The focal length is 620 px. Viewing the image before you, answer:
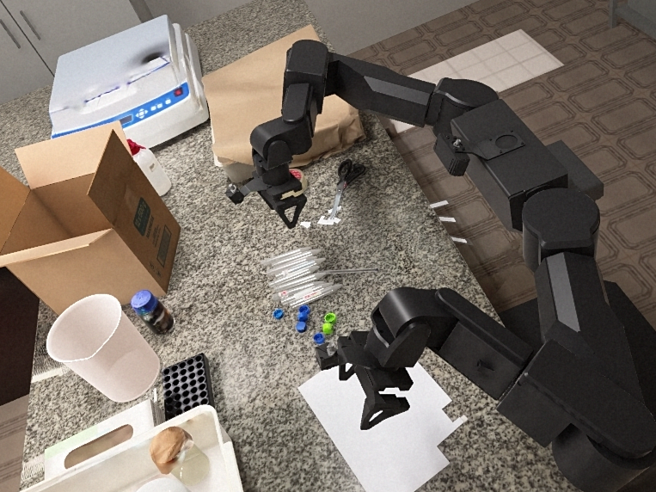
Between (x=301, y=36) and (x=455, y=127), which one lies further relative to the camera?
(x=301, y=36)

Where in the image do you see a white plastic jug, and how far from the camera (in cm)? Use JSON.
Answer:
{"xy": [115, 351], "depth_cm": 119.5}

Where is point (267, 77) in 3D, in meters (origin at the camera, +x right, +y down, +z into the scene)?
(-0.181, -0.505, 1.842)

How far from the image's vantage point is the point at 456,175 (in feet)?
3.573

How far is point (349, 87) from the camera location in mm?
1360

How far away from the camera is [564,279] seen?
914mm

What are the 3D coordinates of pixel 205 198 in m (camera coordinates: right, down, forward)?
(-0.330, -0.130, 1.678)

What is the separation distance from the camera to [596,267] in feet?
3.072

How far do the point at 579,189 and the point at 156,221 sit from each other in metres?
0.955

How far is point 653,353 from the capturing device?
1774mm

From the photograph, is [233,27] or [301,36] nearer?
[301,36]

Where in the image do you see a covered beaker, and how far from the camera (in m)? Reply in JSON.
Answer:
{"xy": [198, 466], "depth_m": 1.099}

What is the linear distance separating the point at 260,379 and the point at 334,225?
16.27 inches

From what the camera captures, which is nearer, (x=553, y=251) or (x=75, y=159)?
(x=553, y=251)

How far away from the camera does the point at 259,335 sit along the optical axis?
1311mm

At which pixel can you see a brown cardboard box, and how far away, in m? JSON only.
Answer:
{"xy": [60, 249], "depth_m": 1.242}

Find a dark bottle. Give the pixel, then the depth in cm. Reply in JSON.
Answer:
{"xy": [162, 319], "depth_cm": 136.3}

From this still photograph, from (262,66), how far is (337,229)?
0.712m

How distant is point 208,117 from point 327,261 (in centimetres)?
76.2

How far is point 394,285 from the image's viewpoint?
50.88 inches

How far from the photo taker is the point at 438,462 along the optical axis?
3.350ft
